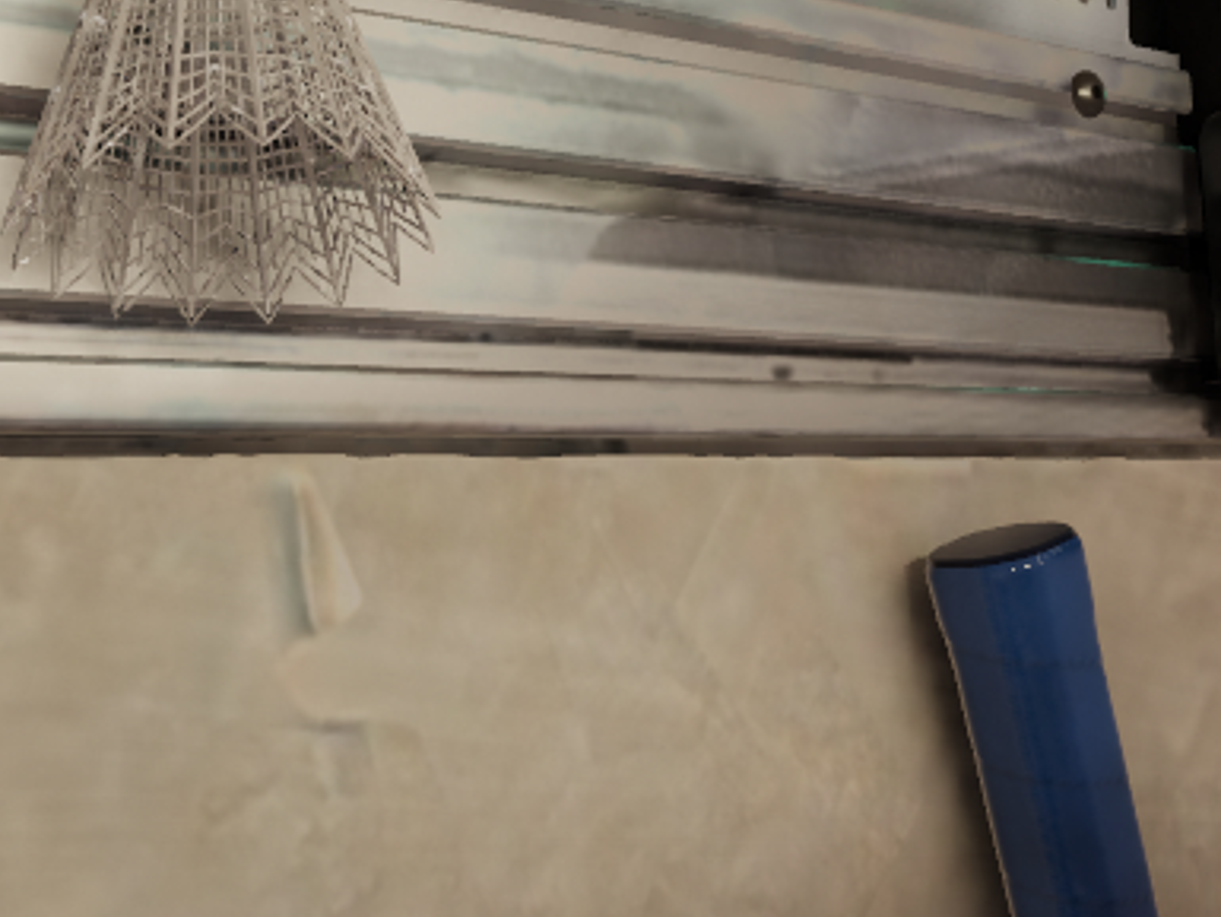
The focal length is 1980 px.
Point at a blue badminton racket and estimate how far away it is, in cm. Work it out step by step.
Location: (1032, 585)
Edge pixels: (993, 837), (1134, 807)
Size in pixels = √((1134 - 993)² + (837 - 807)²) = 144 px
Actual size ≈ 2.7 cm
Depth = focal length × actual size / size in pixels = 1980 × 2.7 / 144 = 37.1 cm
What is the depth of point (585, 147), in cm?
35.5
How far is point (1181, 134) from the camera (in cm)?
47.9
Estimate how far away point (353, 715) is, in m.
0.310
